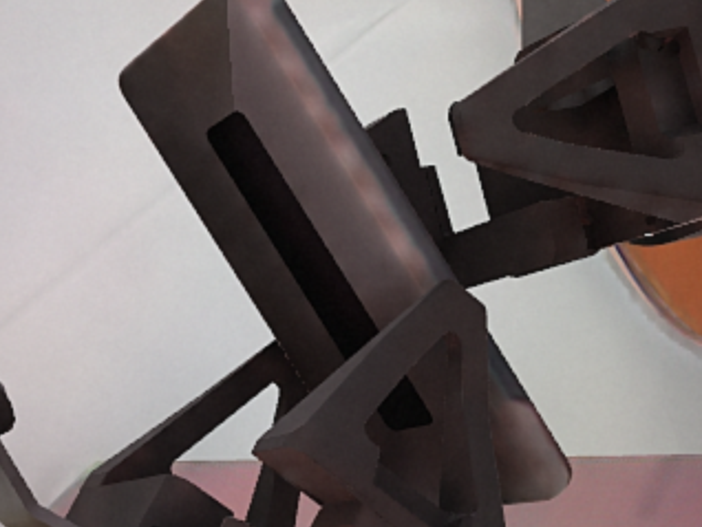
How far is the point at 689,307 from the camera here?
1.877 meters

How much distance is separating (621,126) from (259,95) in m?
0.130

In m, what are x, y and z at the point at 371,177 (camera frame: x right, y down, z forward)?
(0.005, -0.022, 0.342)

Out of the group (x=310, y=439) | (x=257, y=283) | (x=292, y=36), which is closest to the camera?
(x=310, y=439)

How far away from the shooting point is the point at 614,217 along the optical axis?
1.406 feet

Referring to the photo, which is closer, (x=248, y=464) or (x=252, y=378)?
(x=252, y=378)

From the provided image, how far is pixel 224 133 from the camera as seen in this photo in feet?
1.273

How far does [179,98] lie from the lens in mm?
377

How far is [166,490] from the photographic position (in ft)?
1.084

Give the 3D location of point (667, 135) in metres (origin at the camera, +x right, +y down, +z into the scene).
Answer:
(0.086, -0.035, 0.362)

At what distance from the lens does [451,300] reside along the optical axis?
0.341 m

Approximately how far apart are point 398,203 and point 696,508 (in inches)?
14.58

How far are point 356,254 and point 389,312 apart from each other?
1.8 cm

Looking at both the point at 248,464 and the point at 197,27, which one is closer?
the point at 197,27

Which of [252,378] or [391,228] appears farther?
[252,378]

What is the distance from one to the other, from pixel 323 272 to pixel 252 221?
0.026 metres

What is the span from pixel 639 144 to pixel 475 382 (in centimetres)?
8.6

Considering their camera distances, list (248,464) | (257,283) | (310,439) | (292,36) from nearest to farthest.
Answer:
(310,439) → (292,36) → (257,283) → (248,464)

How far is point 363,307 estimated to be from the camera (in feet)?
1.262

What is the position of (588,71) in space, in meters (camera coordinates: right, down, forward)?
(0.071, -0.058, 0.400)

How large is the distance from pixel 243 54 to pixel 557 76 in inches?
3.28

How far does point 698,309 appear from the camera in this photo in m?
1.903

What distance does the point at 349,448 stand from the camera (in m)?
0.294
